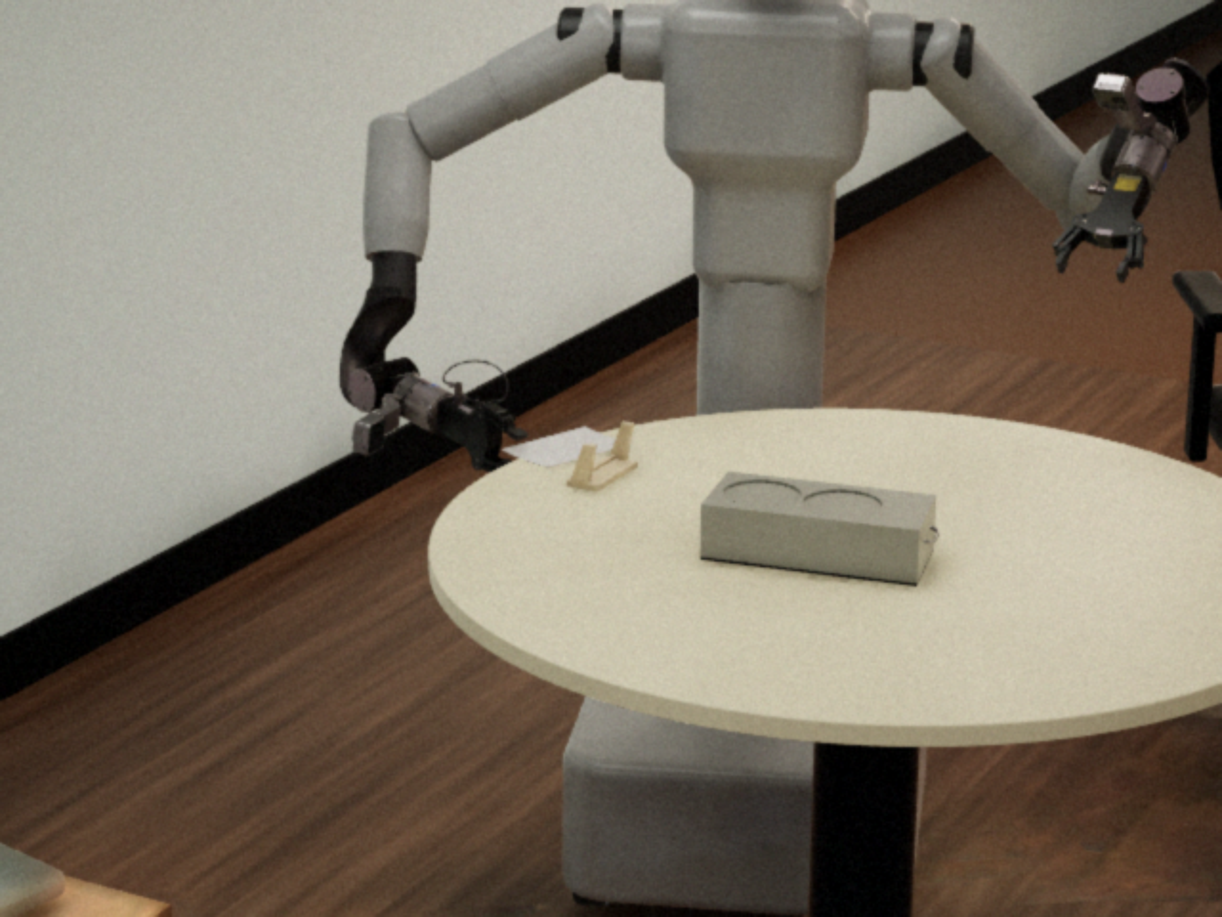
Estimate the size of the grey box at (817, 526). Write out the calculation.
True size ≈ 26.4 cm
Endpoints: (700, 513), (935, 541)
Size in pixels = sqrt((935 - 700)^2 + (541 - 513)^2) = 237 px
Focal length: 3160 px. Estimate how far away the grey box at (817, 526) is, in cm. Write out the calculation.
Distance from the camera = focal length * true size / size in pixels = 3160 * 26.4 / 237 = 352.0 cm
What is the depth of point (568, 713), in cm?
504.2
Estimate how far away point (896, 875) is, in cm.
370.0
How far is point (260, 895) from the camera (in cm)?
442.9
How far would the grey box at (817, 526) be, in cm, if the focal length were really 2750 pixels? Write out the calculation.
Distance from the camera = focal length * true size / size in pixels = 2750 * 26.4 / 237 = 306.3 cm
